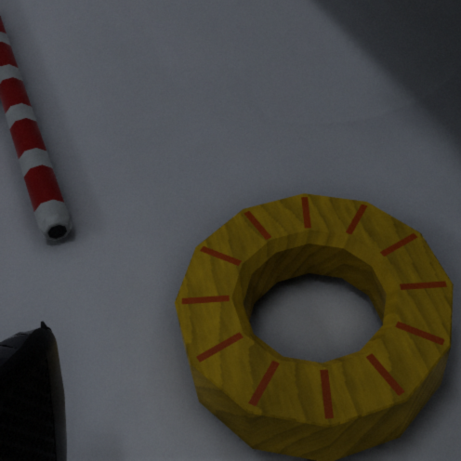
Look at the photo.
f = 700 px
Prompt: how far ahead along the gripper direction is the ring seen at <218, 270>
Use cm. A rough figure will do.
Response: 4 centimetres

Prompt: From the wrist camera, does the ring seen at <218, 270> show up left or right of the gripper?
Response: left

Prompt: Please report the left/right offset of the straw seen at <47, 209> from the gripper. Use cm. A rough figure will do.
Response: left by 6 centimetres

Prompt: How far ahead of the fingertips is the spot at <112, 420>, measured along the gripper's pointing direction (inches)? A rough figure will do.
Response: 1 inch

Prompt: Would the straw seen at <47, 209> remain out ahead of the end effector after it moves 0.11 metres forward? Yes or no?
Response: no

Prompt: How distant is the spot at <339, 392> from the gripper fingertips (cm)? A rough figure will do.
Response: 2 centimetres

